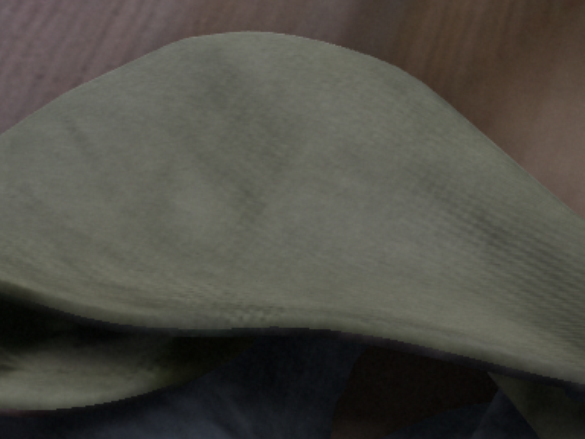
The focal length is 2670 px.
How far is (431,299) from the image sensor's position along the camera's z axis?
1.028ft

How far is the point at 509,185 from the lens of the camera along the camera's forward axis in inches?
13.74

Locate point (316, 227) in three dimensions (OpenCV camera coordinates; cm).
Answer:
(0.3, 0.1, 32.9)

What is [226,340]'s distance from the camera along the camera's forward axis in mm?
311

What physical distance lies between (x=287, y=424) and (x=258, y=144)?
0.127 feet

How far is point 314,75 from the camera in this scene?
355 mm

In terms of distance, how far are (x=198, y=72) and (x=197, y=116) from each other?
1.0 cm

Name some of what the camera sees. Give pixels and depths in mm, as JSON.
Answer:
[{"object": "pale olive-grey sock", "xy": [127, 285], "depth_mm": 304}]

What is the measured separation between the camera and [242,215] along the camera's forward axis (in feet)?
1.076

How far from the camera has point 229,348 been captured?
12.22 inches

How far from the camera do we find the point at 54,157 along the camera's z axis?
32.3cm

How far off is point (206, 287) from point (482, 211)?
0.046 meters

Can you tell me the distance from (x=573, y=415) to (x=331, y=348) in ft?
0.106

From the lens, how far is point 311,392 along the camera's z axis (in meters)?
0.331

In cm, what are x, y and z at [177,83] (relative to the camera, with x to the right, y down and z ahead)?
(-1.5, -1.8, 34.3)

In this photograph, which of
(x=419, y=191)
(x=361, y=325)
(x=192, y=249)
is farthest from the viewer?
(x=419, y=191)

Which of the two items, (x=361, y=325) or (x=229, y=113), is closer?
(x=361, y=325)

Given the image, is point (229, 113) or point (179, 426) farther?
point (229, 113)
